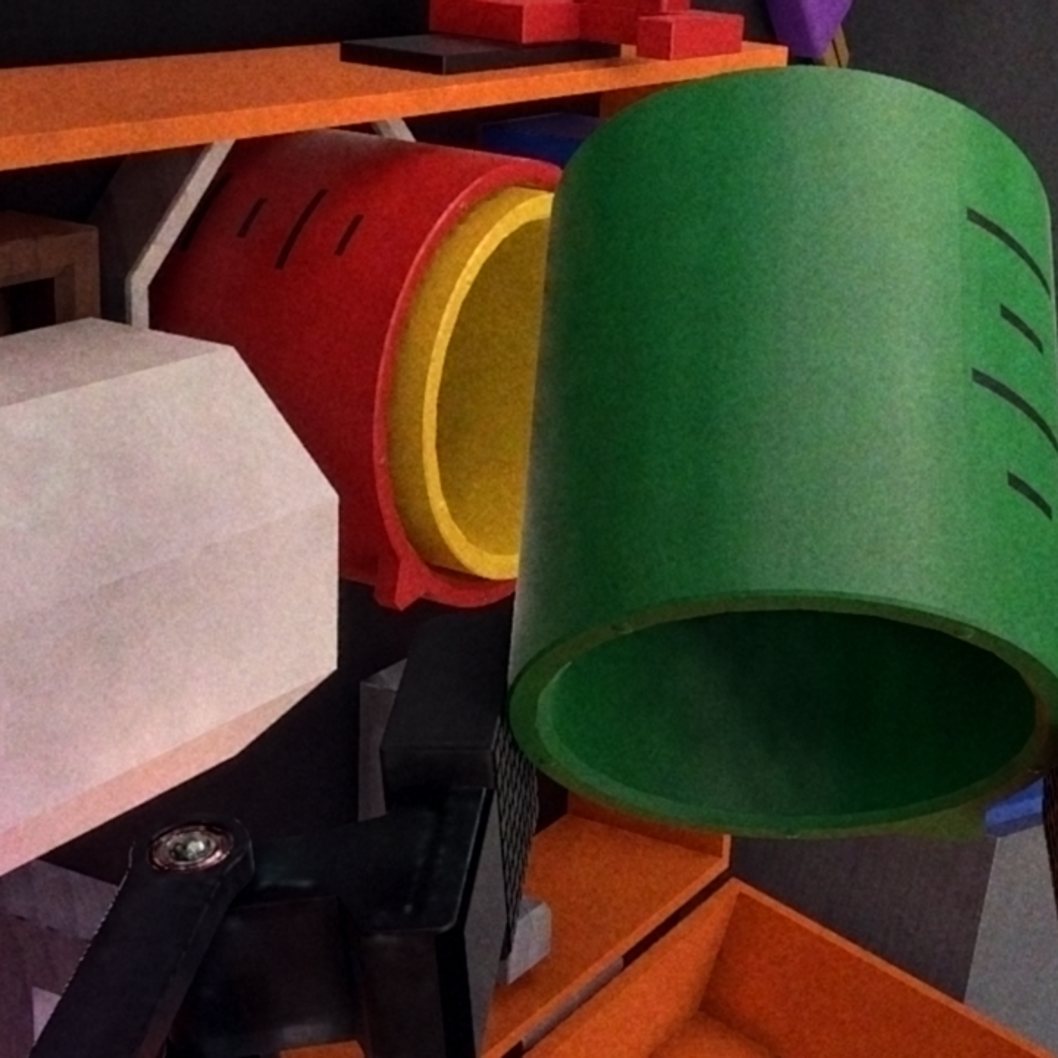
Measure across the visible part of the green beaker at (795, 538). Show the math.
Physical size ≈ 5.8 cm
Endpoints: (789, 838), (807, 66)
Size in pixels = √((807 − 789)² + (838 − 66)²) = 772 px
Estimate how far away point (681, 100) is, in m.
0.155
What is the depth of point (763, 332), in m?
0.143
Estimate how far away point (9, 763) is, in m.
0.184
